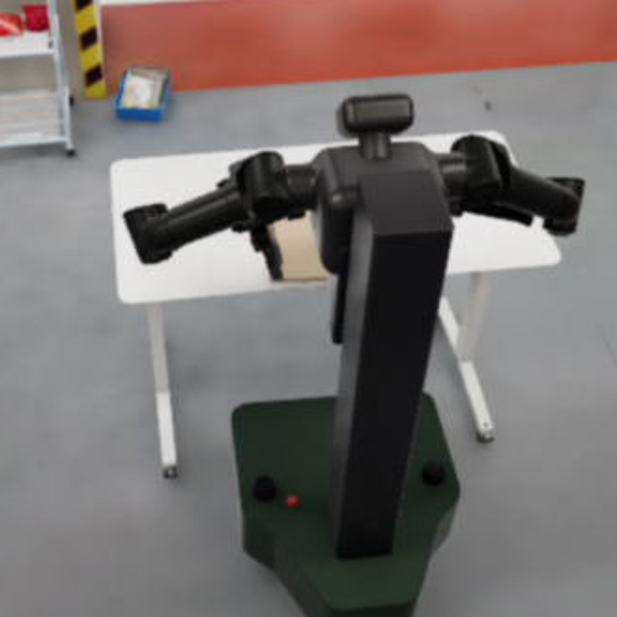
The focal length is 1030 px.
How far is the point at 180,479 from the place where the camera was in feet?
10.525

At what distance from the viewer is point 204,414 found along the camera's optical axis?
3397 millimetres

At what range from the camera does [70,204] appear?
13.561 ft

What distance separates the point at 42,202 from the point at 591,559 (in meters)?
2.494

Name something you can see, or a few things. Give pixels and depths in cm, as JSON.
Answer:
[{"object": "rack", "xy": [40, 47], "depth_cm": 407.6}]

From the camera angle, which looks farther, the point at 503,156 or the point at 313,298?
the point at 313,298

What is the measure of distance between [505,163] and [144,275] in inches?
39.61

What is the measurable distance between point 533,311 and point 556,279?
0.203 metres

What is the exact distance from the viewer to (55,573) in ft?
9.705

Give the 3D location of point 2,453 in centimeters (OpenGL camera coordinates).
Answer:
(-98.5, -46.7, -325.3)

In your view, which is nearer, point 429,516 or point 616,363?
point 429,516

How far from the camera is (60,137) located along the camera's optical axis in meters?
4.297

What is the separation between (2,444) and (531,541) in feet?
5.552

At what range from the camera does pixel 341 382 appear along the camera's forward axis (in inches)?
92.65

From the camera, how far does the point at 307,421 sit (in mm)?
2971

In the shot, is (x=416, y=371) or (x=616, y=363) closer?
(x=416, y=371)

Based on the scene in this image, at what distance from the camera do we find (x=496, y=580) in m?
3.001

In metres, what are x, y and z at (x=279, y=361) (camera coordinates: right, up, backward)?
(-0.101, -0.186, -3.572)
